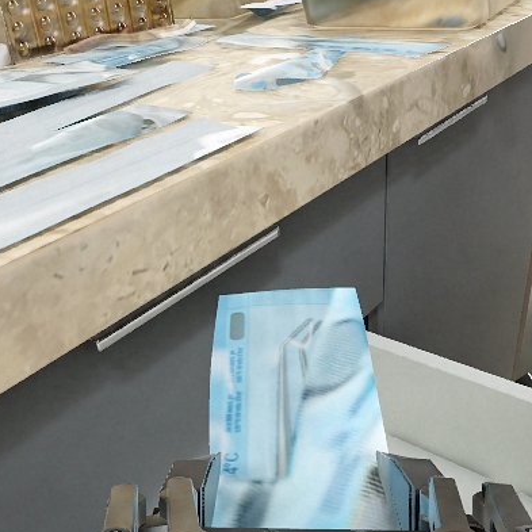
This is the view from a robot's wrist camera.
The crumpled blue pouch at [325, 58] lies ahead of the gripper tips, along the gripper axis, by 30.0 centimeters.
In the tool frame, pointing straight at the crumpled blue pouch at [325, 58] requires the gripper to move up.
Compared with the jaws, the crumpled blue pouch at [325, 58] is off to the right.
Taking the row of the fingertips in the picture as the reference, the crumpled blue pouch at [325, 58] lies above it.
